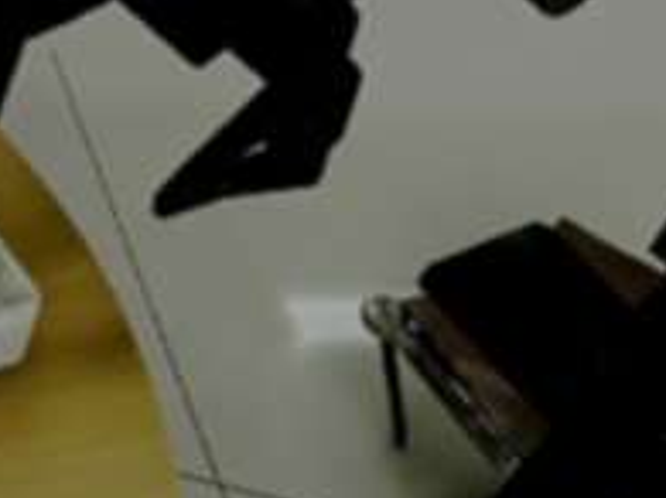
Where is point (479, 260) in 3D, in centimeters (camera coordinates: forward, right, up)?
(62.2, 6.4, -0.5)

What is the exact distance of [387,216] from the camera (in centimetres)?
183.7

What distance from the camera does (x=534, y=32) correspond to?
237.0cm

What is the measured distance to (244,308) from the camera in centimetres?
159.9

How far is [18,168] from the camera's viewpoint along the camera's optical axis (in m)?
0.563

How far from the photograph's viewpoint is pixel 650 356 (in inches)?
22.37

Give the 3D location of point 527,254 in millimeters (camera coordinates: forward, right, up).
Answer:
(631, 86, -2)

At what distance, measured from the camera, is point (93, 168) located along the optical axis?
5.434ft

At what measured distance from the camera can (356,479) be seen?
1.489 meters

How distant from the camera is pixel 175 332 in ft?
5.005

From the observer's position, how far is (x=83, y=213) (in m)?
1.595
